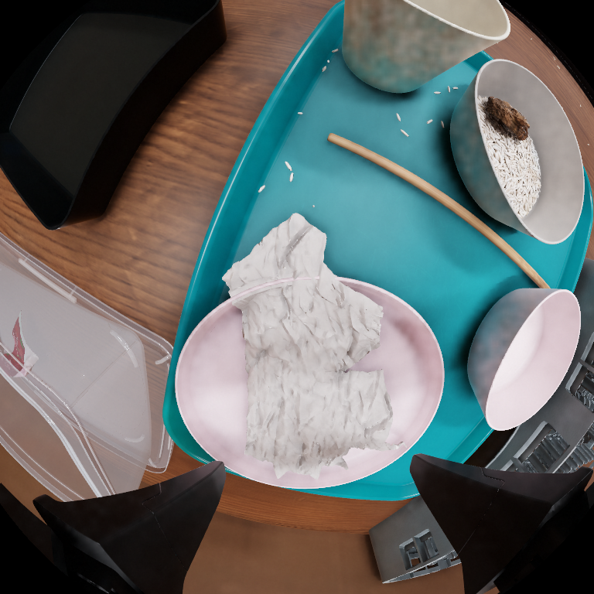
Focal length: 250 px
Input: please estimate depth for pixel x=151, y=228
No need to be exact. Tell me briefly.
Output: Around 14cm.
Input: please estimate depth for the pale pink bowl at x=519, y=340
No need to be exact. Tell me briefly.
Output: Around 16cm.
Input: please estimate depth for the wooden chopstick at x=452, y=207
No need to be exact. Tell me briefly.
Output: Around 13cm.
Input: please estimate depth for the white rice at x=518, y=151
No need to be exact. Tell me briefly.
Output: Around 11cm.
